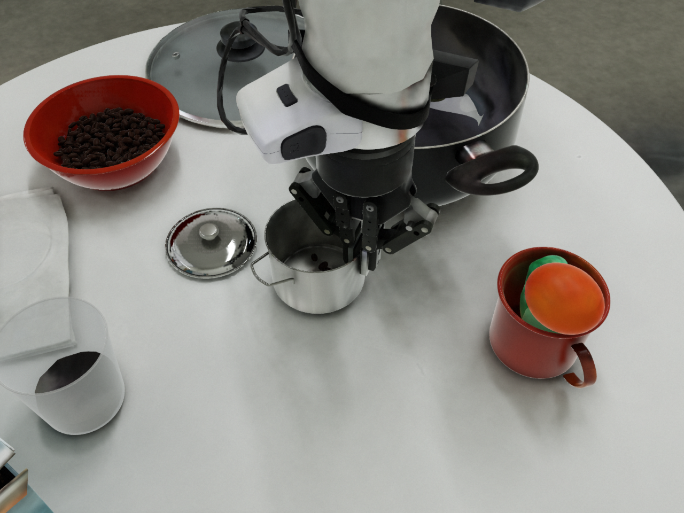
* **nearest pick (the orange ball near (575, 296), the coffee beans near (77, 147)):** the orange ball
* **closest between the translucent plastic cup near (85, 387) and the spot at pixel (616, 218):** the translucent plastic cup near (85, 387)
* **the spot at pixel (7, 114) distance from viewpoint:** 82.0 centimetres
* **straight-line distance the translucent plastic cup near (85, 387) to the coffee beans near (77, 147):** 33.5 centimetres
